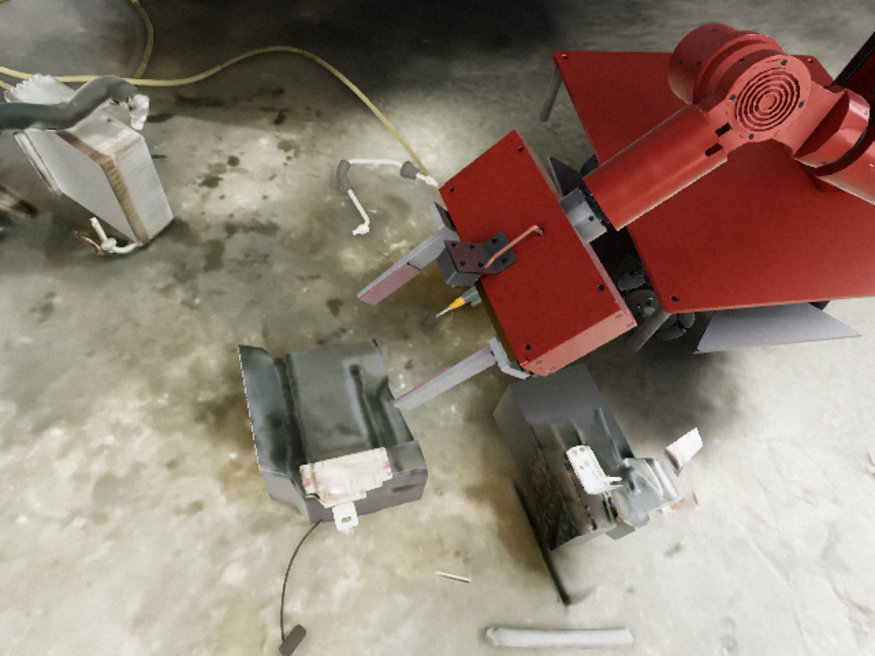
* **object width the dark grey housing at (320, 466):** 21 cm
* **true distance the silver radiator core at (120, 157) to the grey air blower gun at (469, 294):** 60 cm
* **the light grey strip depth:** 76 cm
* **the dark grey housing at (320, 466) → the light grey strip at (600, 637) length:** 44 cm
